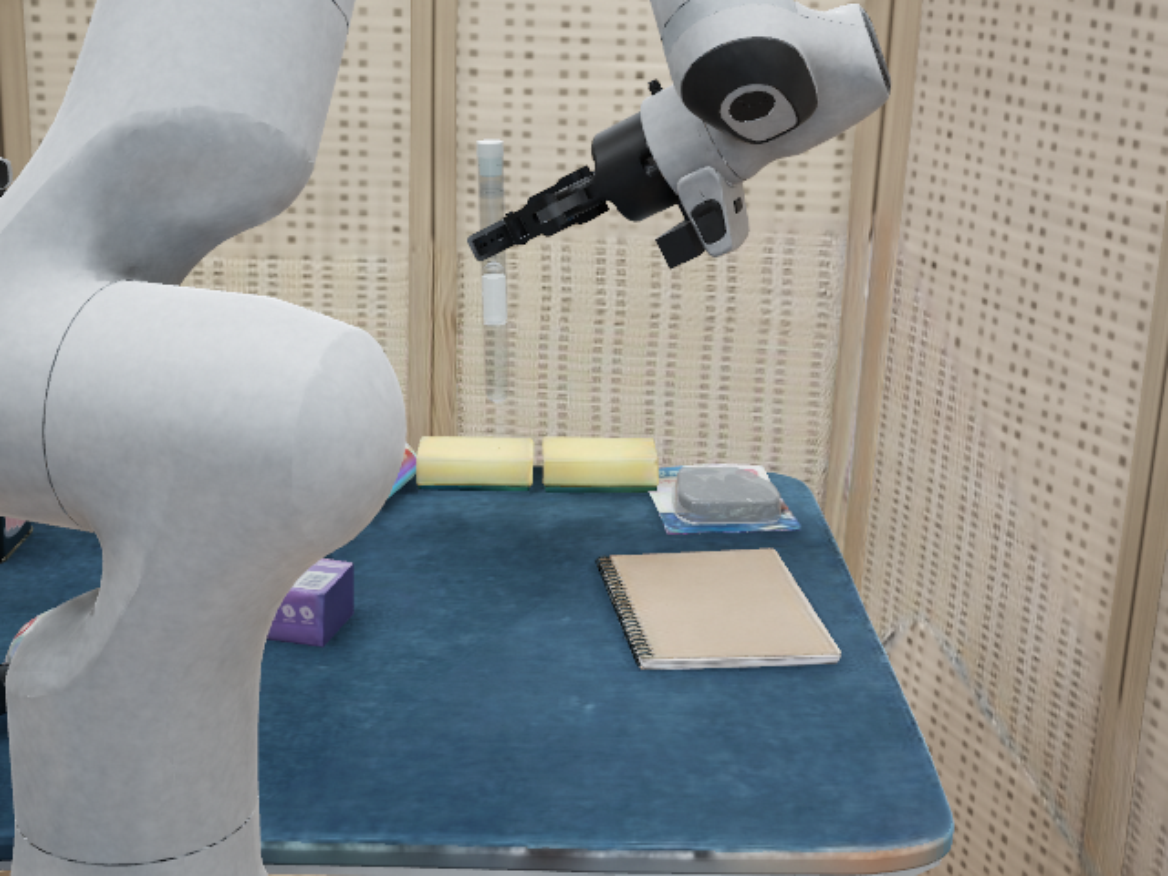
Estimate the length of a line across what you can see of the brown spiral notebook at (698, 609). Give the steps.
Real span ≈ 15.7 cm
Edges: (615, 612), (811, 606)
Apparent span = sqrt((811 - 615)^2 + (612 - 606)^2) = 196 px
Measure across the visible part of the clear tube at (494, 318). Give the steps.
Real span ≈ 12.1 cm
Edges: (493, 255), (497, 403)
Apparent span = sqrt((497 - 493)^2 + (403 - 255)^2) = 148 px
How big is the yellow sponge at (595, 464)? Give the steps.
Real span ≈ 10.7 cm
Edges: (544, 464), (658, 464)
Apparent span = 658 - 544 = 114 px
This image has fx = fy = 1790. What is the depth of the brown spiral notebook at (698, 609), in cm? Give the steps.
Depth = focal length * real span / apparent span = 1790 * 15.7 / 196 = 143.4 cm
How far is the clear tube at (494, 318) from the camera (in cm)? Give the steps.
Depth = focal length * real span / apparent span = 1790 * 12.1 / 148 = 146.3 cm
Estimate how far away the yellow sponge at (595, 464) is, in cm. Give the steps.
Depth = focal length * real span / apparent span = 1790 * 10.7 / 114 = 168.0 cm
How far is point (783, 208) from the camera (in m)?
2.01
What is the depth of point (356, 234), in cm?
207.3
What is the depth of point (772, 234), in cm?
201.9
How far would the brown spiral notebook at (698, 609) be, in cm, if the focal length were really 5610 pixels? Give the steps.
Depth = focal length * real span / apparent span = 5610 * 15.7 / 196 = 449.4 cm
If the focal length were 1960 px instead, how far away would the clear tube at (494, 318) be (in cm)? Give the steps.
Depth = focal length * real span / apparent span = 1960 * 12.1 / 148 = 160.2 cm
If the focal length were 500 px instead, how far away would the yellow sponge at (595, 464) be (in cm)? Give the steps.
Depth = focal length * real span / apparent span = 500 * 10.7 / 114 = 46.9 cm
